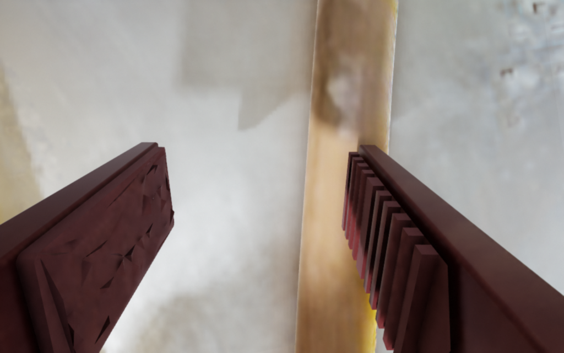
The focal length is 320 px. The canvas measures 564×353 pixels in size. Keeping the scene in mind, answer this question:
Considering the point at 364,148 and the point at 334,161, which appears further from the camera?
the point at 334,161

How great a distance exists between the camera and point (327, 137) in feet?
0.331

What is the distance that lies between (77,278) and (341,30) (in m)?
0.094

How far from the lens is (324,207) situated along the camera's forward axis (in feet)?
0.331

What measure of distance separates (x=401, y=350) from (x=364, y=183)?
29 millimetres

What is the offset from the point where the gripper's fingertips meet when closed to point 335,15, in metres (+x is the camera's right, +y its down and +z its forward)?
(0.022, -0.054, 0.022)

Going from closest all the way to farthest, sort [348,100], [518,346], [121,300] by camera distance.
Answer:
[518,346] → [121,300] → [348,100]

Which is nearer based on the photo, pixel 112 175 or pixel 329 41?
pixel 112 175

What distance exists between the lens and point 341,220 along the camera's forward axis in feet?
0.323

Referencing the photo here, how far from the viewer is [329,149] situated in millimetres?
100

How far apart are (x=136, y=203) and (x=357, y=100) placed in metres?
0.070

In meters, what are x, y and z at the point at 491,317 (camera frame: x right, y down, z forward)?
(0.019, 0.013, 0.029)

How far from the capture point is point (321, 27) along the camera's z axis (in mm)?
105

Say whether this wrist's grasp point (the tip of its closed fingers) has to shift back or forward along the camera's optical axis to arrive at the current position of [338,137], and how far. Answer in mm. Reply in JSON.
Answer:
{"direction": "forward", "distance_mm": 21}

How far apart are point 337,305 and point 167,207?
0.196ft

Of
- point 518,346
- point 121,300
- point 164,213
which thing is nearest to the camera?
point 518,346

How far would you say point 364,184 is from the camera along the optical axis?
61 mm

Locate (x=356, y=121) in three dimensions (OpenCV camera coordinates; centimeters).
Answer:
(2.3, -1.7, 9.8)

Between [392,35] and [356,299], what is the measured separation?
0.085 metres

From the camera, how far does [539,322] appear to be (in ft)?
0.085

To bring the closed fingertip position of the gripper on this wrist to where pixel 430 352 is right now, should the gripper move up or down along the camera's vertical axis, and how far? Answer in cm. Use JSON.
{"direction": "down", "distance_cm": 1.8}

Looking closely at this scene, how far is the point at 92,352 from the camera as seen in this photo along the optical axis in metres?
0.045

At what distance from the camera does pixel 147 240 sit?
0.064 m

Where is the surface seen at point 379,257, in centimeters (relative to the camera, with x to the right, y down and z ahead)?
(1.6, 1.3, 5.2)

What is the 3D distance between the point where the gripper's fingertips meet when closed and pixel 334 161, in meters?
0.031

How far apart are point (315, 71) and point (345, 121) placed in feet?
0.073
